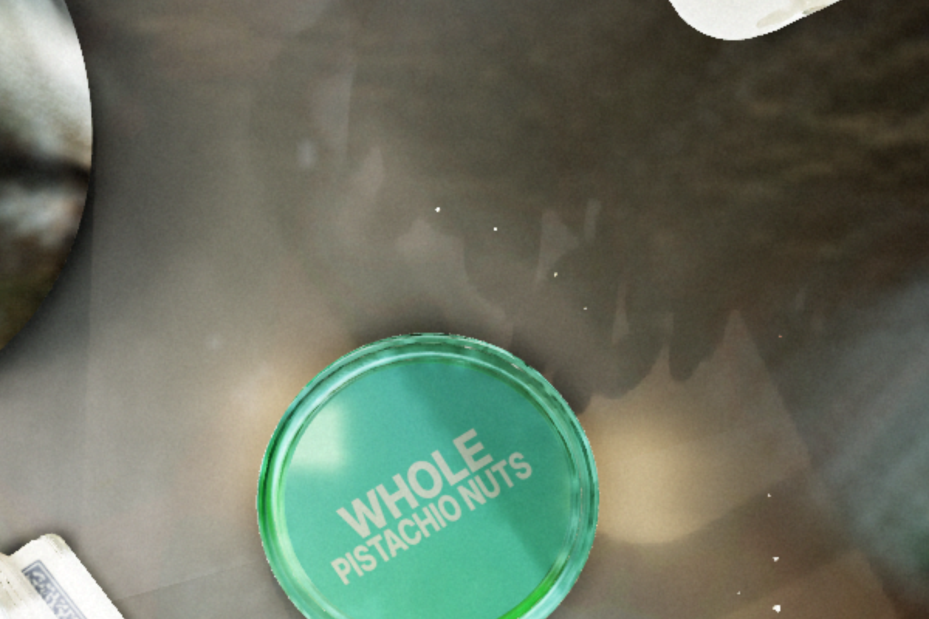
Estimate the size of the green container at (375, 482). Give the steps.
Actual size ≈ 8.8 cm
Edge pixels: (308, 618), (546, 380)
Apparent size = sqrt((546 - 308)^2 + (618 - 380)^2) = 337 px
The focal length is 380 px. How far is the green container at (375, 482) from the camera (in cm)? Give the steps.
Depth = focal length * actual size / apparent size = 380 * 8.8 / 337 = 9.9 cm
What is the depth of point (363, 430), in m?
0.097
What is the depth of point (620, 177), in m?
0.096
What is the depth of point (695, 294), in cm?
9.8
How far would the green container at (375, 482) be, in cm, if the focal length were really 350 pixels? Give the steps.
Depth = focal length * actual size / apparent size = 350 * 8.8 / 337 = 9.1 cm
